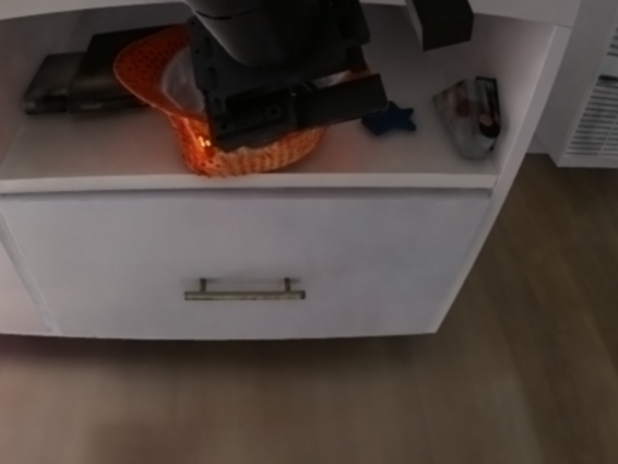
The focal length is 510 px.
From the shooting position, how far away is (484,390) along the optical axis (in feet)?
2.578

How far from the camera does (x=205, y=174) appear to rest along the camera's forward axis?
0.459 meters

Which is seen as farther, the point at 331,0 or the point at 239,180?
the point at 239,180

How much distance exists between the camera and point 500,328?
0.871 meters

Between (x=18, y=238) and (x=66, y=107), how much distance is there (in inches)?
6.21

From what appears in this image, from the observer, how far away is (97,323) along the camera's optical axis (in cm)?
62.8

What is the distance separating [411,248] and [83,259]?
0.366m

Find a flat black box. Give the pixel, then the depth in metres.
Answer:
(61, 69), 0.542 metres

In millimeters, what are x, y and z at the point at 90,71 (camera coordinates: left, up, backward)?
(251, 190, -540)

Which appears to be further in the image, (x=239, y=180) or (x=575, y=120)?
(x=575, y=120)

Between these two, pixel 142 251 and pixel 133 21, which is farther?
pixel 133 21

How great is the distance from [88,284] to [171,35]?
0.306 metres

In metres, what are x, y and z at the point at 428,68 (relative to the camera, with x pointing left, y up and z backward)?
(-0.164, 0.214, -0.648)

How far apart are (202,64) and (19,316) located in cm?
51.7

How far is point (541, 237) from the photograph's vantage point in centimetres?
103.2

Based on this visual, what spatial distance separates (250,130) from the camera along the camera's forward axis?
27.9cm

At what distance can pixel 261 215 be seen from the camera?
1.656 feet

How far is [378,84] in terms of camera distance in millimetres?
271

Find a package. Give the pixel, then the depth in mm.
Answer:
[461, 106], 516 mm
